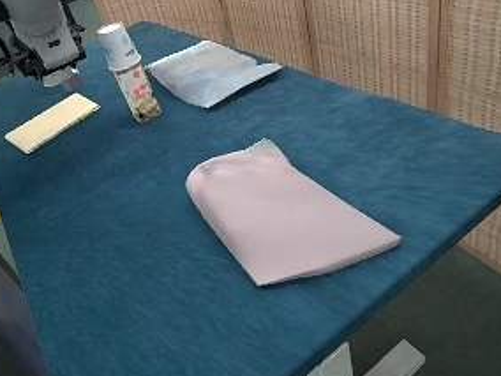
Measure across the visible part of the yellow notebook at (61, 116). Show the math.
Actual size ≈ 21.0 cm
Opposite edges: (16, 144), (89, 100)
Size in the image = √((89 − 16)² + (144 − 100)²) = 85 px
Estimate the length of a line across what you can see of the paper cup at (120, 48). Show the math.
Actual size ≈ 9.8 cm
Opposite edges: (112, 23), (127, 68)
Size in the image = √((127 − 112)² + (68 − 23)²) = 47 px
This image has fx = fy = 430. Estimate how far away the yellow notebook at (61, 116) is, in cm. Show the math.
Distance from the camera = focal length × actual size / size in the image = 430 × 21.0 / 85 = 106.2 cm
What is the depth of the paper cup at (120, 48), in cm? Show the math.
Distance from the camera = focal length × actual size / size in the image = 430 × 9.8 / 47 = 89.7 cm
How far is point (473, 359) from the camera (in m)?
1.120
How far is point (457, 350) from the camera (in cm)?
114.7
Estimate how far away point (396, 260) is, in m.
0.527
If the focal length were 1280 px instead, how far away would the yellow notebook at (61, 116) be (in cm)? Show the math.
Distance from the camera = focal length × actual size / size in the image = 1280 × 21.0 / 85 = 316.2 cm
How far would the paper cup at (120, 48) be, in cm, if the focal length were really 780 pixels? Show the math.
Distance from the camera = focal length × actual size / size in the image = 780 × 9.8 / 47 = 162.6 cm
